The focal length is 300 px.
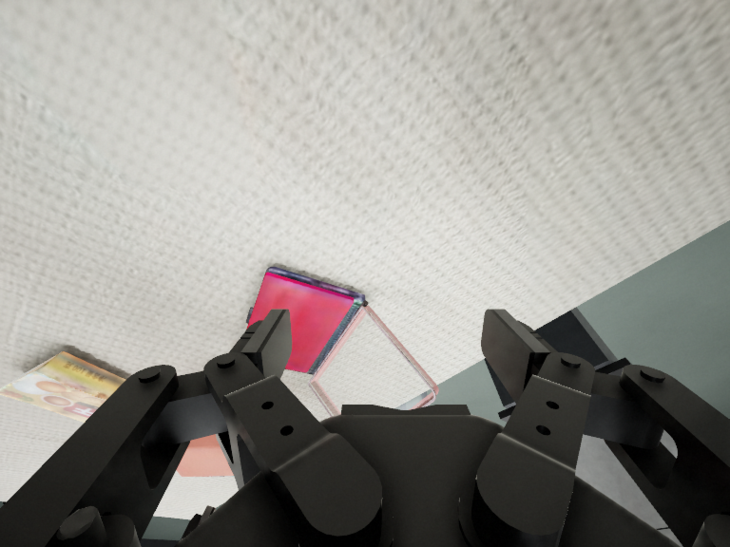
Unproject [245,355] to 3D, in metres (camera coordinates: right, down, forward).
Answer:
(-0.036, 0.025, 0.093)

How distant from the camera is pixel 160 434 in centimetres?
8.3

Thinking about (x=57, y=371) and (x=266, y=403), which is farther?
(x=57, y=371)

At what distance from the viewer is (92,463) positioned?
0.058 meters

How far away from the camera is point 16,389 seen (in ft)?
0.916

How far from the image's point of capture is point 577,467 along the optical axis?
1.128ft

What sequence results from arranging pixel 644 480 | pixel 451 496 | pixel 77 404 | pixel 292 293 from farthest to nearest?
pixel 77 404, pixel 292 293, pixel 644 480, pixel 451 496

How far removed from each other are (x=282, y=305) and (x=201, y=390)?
158 millimetres

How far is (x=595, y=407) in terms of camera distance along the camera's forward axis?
0.085 meters

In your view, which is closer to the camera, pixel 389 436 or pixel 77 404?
pixel 389 436

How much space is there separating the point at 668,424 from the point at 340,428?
76mm

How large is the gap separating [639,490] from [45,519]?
1.457 ft

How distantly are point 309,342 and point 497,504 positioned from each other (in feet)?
0.800

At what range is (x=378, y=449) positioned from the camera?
6.2 cm

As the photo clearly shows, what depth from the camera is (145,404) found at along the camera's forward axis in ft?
0.240

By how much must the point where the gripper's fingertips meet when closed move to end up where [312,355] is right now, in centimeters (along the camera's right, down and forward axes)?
(-6.0, 5.5, 14.8)

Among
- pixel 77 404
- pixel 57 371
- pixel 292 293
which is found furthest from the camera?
pixel 77 404

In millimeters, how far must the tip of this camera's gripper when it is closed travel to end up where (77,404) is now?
356

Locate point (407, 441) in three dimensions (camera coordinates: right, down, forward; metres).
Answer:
(0.009, 0.035, 0.064)

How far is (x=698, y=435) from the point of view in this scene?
64mm

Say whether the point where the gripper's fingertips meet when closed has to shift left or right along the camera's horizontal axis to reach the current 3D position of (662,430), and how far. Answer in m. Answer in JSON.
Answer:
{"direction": "right", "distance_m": 0.070}

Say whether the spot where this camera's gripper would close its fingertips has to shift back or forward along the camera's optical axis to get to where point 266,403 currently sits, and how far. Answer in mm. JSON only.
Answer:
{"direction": "back", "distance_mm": 74}

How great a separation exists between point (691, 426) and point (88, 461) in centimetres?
12.4

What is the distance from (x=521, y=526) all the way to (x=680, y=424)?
0.056 metres

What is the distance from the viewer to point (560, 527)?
0.133 feet

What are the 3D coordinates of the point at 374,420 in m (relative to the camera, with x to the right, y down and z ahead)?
(0.002, 0.034, 0.070)
